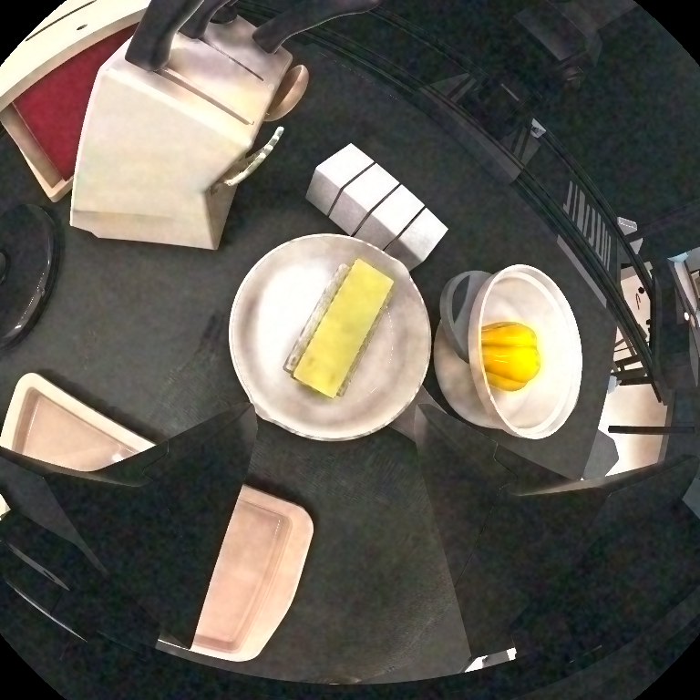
Input: Depth to the cream knife block located at [126, 141], please. Round it.
Output: About 8cm
Input: If I'm looking through this camera, how far away is the white block located at [389, 216]? Round it.
Output: About 18cm
Input: How far is the light grey-beige pot located at [534, 407] from me, looking through this camera? Round it.
Output: About 21cm
Input: What depth does the camera see point [489, 248] at? Round it.
Output: About 25cm
Input: From the camera's point of view, is point [433, 624] or point [645, 202] farther away?
Output: Point [645, 202]
